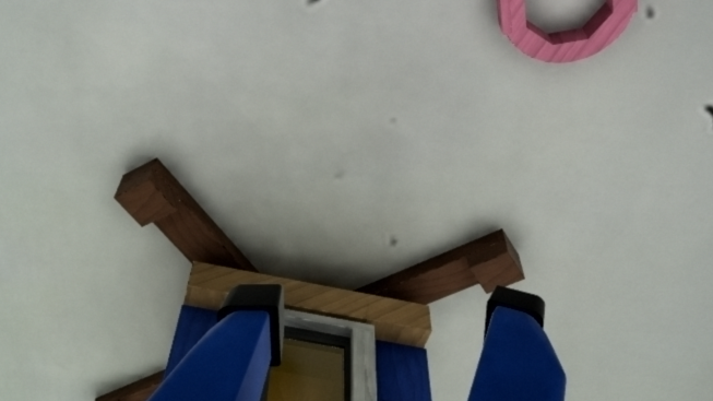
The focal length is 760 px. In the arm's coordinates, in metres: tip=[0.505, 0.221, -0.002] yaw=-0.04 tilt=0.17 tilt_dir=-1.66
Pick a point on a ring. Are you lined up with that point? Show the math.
Ring: pixel (531, 40)
Where the gripper would land: (345, 122)
Gap right in the image ≈ 0.051 m
Gap up in the image ≈ 0.032 m
Image right, in the arm's axes = (cos(yaw), sin(yaw)) = (cos(-0.04), sin(-0.04)) = (0.999, -0.040)
Image up, in the arm's axes = (-sin(yaw), cos(yaw)) = (0.040, 0.999)
Move = gap right × image right + gap up × image up = 0.051 × (0.999, -0.040) + 0.032 × (0.040, 0.999) = (0.052, 0.030) m
New position = tip + move = (0.505, 0.221) + (0.052, 0.030) = (0.557, 0.251) m
Length of the move = √(0.052² + 0.030²) = 0.060 m
Lined up (within 0.02 m)? 0.060 ≥ 0.02, so no
